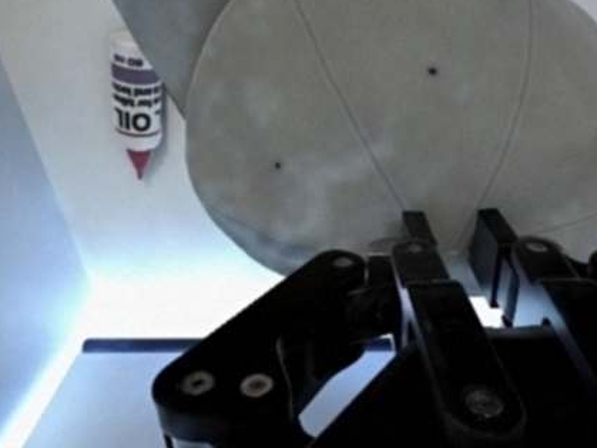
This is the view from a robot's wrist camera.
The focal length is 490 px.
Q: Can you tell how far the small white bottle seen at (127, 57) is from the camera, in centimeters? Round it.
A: 44
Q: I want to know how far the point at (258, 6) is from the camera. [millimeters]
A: 171
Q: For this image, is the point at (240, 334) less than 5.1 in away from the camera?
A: Yes
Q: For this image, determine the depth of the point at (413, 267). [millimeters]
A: 113
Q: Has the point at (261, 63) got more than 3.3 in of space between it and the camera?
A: Yes
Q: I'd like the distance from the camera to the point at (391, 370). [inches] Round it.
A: 3
